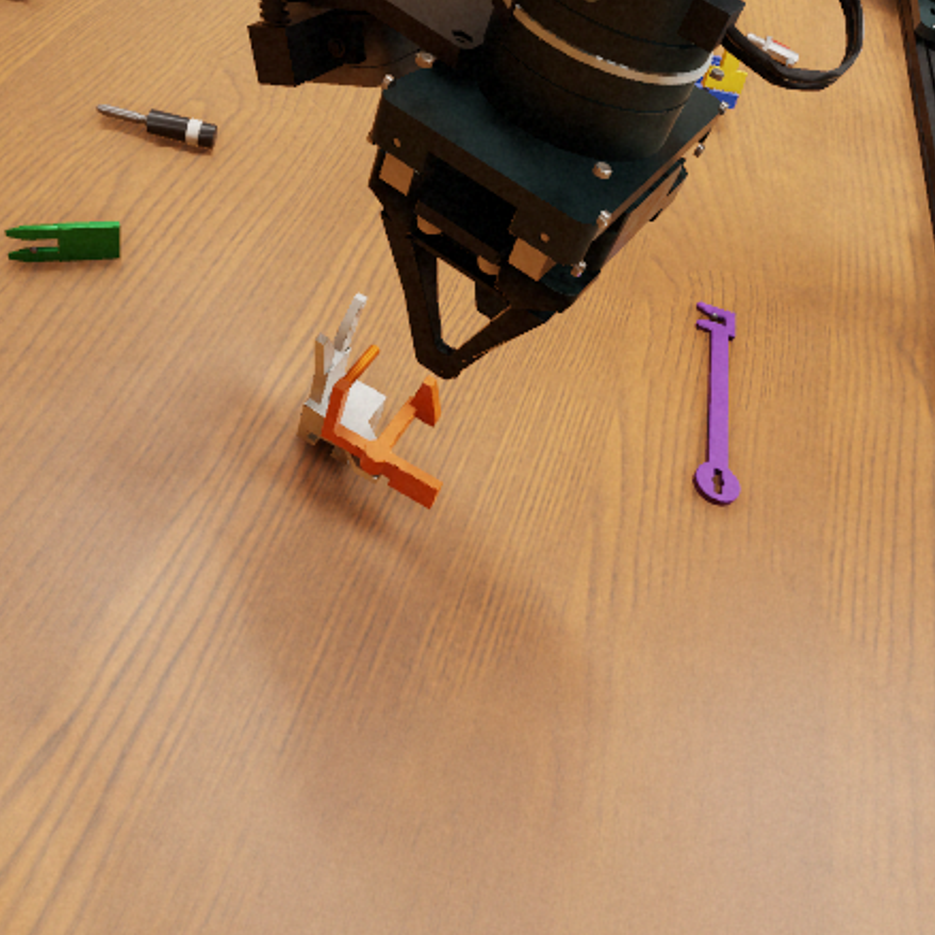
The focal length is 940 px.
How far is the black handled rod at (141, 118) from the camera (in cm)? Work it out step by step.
Physical size ≈ 6.5 cm
Edges: (95, 107), (217, 138)
Apparent size = √((217 − 95)² + (138 − 107)²) = 126 px
Depth = focal length × physical size ÷ apparent size = 940 × 6.5 ÷ 126 = 48.5 cm
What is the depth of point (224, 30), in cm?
59.8
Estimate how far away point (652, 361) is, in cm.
50.3
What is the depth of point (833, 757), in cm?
37.6
